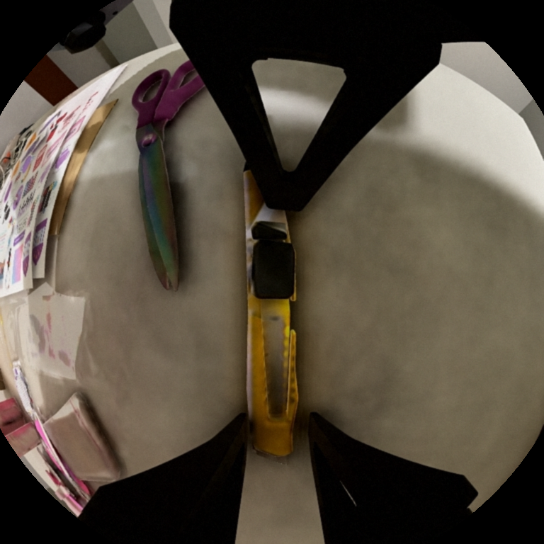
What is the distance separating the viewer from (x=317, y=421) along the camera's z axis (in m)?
0.070

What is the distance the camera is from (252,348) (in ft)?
0.260

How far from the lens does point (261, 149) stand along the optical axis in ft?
0.201

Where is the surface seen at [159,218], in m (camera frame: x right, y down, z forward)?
(-0.056, -0.027, 0.097)

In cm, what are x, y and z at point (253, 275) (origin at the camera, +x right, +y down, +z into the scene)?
(-0.7, 0.1, 8.2)

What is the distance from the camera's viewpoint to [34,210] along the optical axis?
11.0 centimetres

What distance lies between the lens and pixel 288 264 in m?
0.082

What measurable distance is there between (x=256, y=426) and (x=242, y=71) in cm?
12.6

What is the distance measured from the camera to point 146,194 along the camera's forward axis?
0.100 m

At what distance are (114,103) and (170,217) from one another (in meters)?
0.182

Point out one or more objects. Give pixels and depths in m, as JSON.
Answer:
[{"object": "yellow utility knife", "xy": [273, 324], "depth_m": 0.084}, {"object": "purple handled scissors", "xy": [154, 113], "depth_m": 0.108}, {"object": "blotchy white sheet", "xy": [49, 315], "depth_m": 0.103}]

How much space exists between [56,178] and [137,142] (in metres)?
0.118

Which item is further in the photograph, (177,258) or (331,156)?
(177,258)

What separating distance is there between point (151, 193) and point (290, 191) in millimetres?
76

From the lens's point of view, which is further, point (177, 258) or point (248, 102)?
point (177, 258)

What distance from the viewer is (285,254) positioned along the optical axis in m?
0.083

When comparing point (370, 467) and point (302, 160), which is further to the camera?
point (302, 160)

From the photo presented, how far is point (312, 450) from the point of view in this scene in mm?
69
